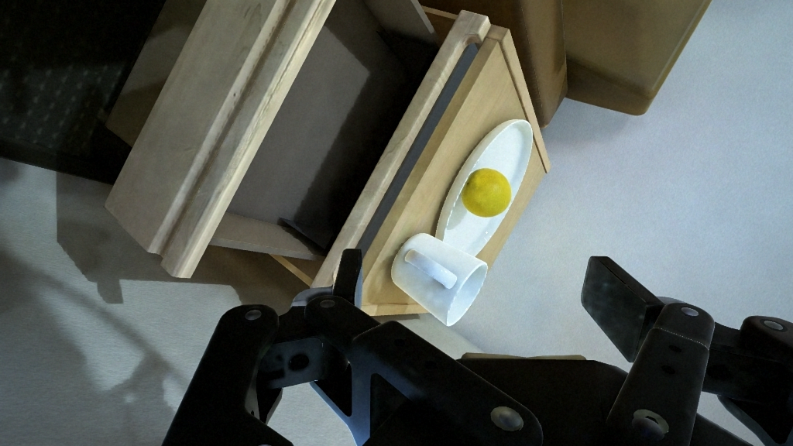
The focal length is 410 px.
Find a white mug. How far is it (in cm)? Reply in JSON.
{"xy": [447, 280], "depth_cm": 44.2}
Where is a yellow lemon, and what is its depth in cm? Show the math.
Pixel: (492, 195)
Opposite edges: (476, 215), (498, 171)
Size in pixels = sqrt((498 - 476)^2 + (215 - 171)^2) = 49 px
Actual size ≈ 6.6 cm
Distance from the camera = focal length * actual size / size in pixels = 410 * 6.6 / 49 = 55.2 cm
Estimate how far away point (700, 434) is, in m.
0.08
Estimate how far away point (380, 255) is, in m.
0.50
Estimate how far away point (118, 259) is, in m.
0.55
